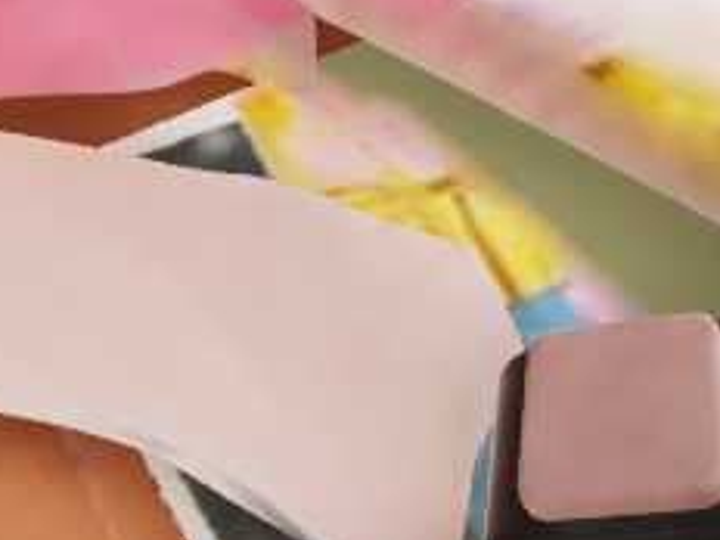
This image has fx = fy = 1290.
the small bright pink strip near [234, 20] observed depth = 20.3 cm
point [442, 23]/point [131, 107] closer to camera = point [442, 23]
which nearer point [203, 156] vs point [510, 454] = point [510, 454]
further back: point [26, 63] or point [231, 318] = point [26, 63]
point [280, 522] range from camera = 15.9 cm
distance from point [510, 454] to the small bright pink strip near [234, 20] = 9.7 cm
